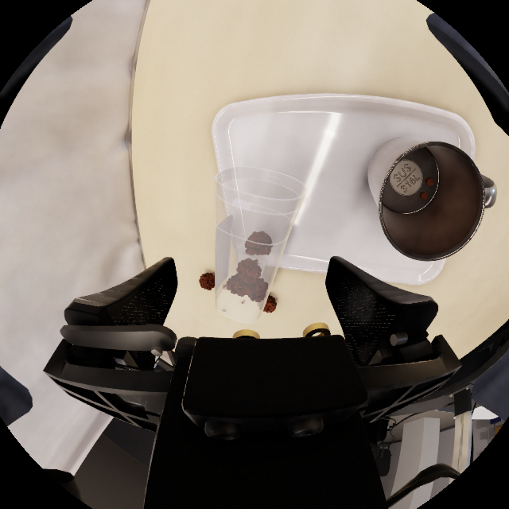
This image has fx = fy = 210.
### Along the gripper's pointing direction, how far is the fingertip plane from the clear container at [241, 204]?
3.4 cm

### Which is more near to the fingers, point [365, 242] or the steel mug?
point [365, 242]

### Compute the displacement from the fingertips to point [202, 54] in the end-effector frame.
left 5.4 cm, up 19.2 cm and forward 12.4 cm

### I need to center on point [333, 71]. Shift left or right?
right

### Estimate the sideways and vertical offset of the clear container from the gripper's line of sight.
left 0.8 cm and up 3.2 cm

### how far till the fingertips are even with point [333, 71]
7.7 cm

